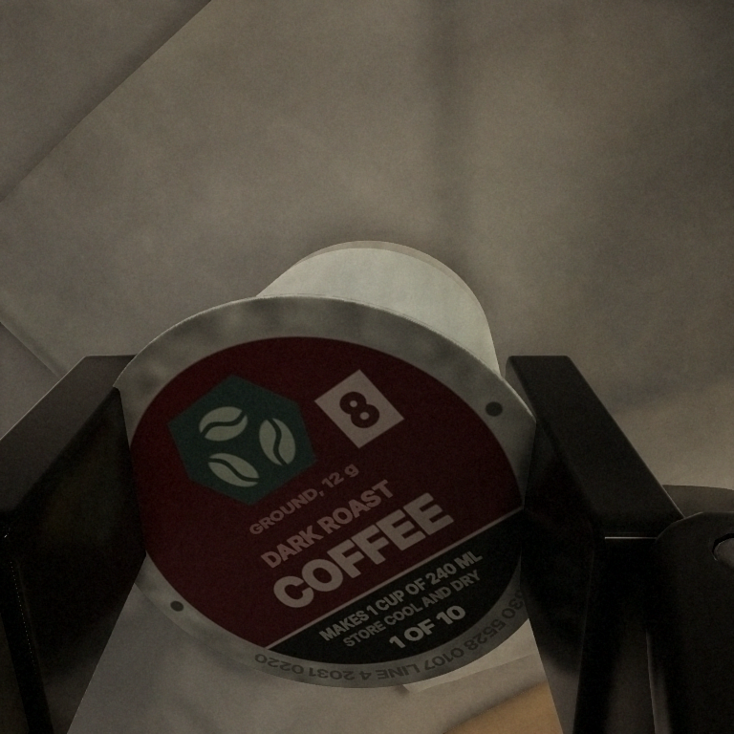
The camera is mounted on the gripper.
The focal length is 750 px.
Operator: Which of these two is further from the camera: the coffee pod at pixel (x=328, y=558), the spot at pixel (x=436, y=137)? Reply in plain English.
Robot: Between the coffee pod at pixel (x=328, y=558) and the spot at pixel (x=436, y=137), the more distant from the lens is the spot at pixel (x=436, y=137).
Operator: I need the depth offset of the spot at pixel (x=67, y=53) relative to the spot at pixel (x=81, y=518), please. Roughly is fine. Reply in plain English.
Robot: Compared with the spot at pixel (x=81, y=518), the spot at pixel (x=67, y=53) is farther from the lens by 7 cm.
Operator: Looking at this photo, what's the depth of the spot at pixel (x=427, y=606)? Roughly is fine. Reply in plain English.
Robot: Seen from the camera, the spot at pixel (x=427, y=606) lies at a depth of 8 cm.
